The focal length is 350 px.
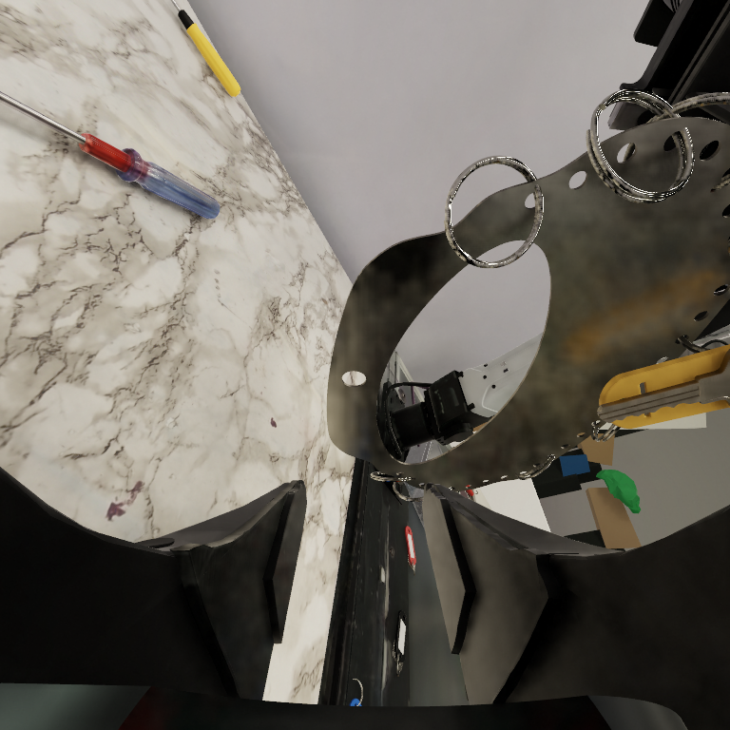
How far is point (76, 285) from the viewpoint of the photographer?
0.211 meters

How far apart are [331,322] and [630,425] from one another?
45.9 centimetres

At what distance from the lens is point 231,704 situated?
1.3 cm

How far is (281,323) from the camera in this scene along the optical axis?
409 millimetres

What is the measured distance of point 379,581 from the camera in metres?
0.390

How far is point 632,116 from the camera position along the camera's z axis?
134 millimetres

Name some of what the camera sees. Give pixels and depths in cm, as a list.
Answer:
- key tag [399, 639]: 37.7 cm
- flat ring shaped plate [630, 282]: 9.7 cm

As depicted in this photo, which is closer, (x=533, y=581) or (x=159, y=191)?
(x=533, y=581)

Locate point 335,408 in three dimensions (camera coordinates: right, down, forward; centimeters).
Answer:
(-1.2, 1.7, 13.6)

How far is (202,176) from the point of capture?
0.375 m

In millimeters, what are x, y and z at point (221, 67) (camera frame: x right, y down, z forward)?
(-199, -414, 485)

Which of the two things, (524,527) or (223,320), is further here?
(223,320)

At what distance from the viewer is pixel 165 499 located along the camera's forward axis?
0.694 feet

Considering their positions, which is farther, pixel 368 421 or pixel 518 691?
pixel 368 421

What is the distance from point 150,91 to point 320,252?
12.27 inches

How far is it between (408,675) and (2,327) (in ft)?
1.512

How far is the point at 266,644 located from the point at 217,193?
42.1cm

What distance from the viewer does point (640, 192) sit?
0.220 ft
